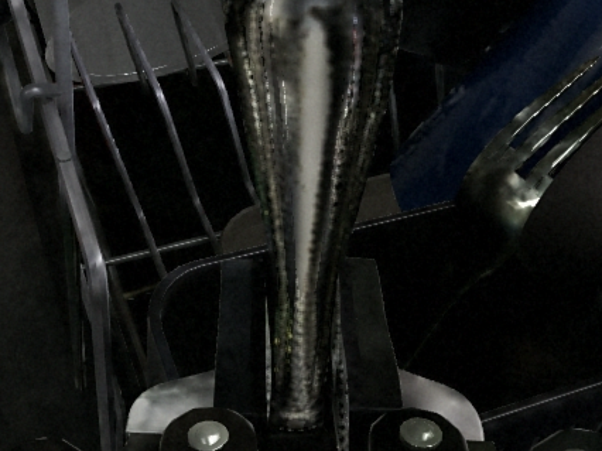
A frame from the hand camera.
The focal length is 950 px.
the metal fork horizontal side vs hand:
Right
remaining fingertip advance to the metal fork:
0.074 m
